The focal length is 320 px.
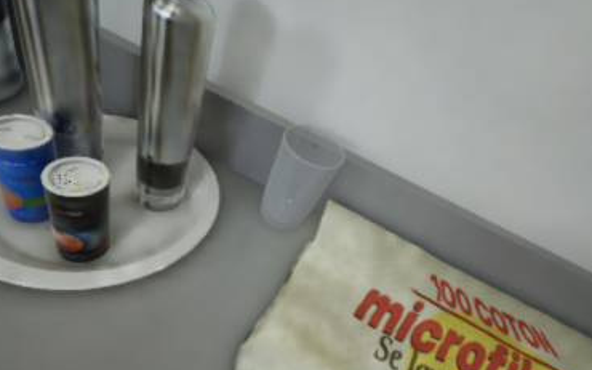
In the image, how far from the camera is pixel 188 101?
0.899ft

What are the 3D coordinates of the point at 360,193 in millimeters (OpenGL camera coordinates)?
(86, -11, -410)

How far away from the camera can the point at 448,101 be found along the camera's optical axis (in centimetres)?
33.0

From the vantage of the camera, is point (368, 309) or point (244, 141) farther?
point (244, 141)

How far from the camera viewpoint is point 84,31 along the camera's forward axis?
0.819ft

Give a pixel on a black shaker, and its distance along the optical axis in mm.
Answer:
(76, 229), 265 mm

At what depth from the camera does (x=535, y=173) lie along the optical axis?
348mm

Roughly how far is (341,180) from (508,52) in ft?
0.722

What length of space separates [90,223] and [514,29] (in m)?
0.398

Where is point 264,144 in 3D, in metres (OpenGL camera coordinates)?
(-0.037, 0.050, -0.407)

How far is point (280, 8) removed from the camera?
32.5 centimetres

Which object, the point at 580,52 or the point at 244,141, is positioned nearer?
the point at 580,52

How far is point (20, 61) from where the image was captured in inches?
17.20

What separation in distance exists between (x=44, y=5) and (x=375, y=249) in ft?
1.209

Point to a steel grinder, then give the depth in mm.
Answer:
[165,178], 327 mm

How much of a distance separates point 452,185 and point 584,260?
0.214 metres

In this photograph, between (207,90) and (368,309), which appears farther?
(207,90)

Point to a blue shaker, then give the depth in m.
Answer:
(23, 186), 0.276 m

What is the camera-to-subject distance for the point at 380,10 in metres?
0.300

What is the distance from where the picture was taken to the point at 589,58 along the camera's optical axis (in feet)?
0.890

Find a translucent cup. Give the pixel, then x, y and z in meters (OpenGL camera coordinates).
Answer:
(298, 196), at (0.004, -0.012, -0.352)
